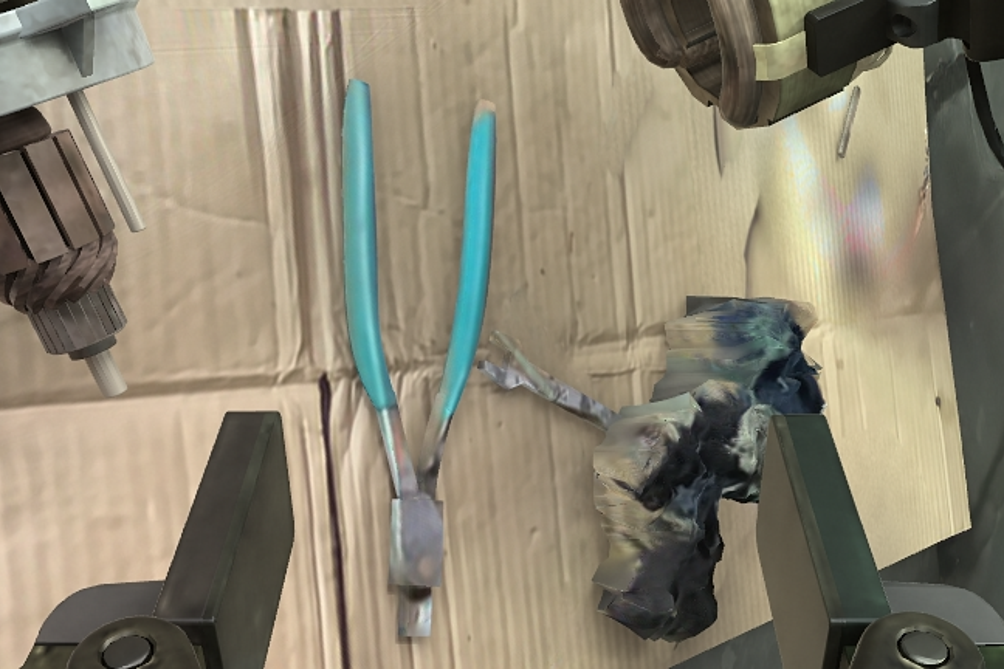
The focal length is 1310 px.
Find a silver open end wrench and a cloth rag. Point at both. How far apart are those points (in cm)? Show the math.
Silver open end wrench: pixel (594, 412), depth ≈ 67.6 cm
Cloth rag: pixel (671, 437), depth ≈ 66.4 cm
Gap across the image ≈ 4.0 cm
Depth gap = 67.6 − 66.4 = 1.2 cm
Distance = √(gap across the image² + depth gap²) = √(4.0² + 1.2²) = 4.2 cm
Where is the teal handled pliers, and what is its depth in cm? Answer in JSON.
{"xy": [412, 531], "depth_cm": 56.1}
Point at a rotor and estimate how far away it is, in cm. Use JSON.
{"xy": [36, 265], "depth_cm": 36.7}
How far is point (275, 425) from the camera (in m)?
0.160
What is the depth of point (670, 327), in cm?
74.1
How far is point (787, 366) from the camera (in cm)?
70.4
